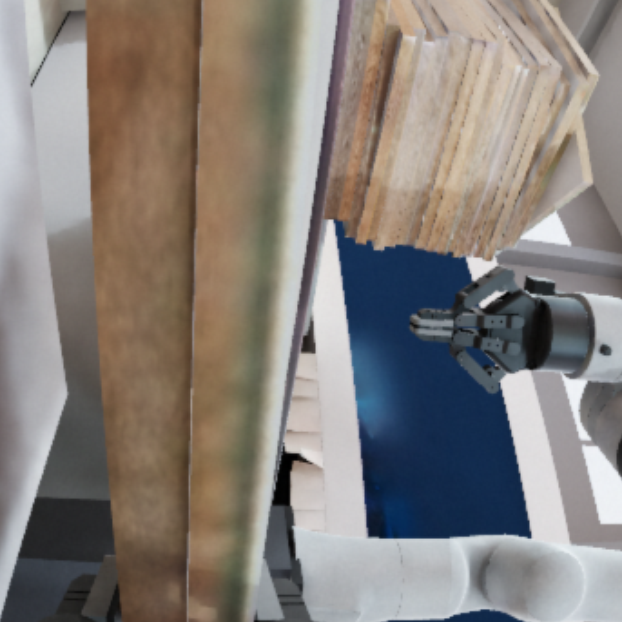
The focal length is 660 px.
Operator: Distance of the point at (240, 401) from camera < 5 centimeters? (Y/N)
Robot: N.
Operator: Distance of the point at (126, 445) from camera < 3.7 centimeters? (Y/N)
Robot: N.
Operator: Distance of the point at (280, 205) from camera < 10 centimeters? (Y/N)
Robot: Y.
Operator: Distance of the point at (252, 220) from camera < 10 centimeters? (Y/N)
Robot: Y.
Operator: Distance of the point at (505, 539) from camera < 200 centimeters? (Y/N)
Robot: Y.
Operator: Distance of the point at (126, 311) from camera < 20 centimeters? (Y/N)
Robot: Y.
